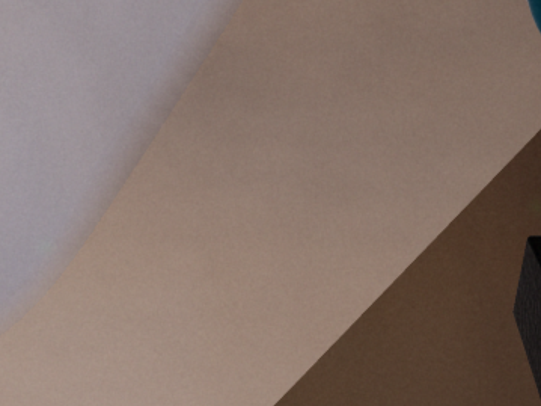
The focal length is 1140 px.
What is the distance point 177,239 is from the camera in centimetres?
31.6

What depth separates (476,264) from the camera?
0.774 m

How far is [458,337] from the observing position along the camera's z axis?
0.718 m

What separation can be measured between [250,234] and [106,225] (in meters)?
0.040

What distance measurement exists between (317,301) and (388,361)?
0.345 meters

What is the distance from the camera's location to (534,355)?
0.478 feet

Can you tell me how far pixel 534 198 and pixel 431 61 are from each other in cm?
61.0

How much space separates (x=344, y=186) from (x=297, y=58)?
46 mm

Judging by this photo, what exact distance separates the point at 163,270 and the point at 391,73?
0.094m

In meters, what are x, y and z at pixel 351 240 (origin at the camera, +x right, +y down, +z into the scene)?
(0.022, 0.010, 0.318)

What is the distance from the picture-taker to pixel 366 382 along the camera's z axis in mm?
653

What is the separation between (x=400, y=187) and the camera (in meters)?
0.303

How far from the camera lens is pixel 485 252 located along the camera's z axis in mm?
787

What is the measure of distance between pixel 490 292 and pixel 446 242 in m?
0.043

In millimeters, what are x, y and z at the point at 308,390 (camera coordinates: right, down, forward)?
(20, 102, 627)

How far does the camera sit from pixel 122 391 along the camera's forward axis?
371mm

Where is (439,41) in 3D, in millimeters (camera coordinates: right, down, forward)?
(39, -38, 267)

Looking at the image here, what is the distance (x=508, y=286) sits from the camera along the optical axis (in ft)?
2.547
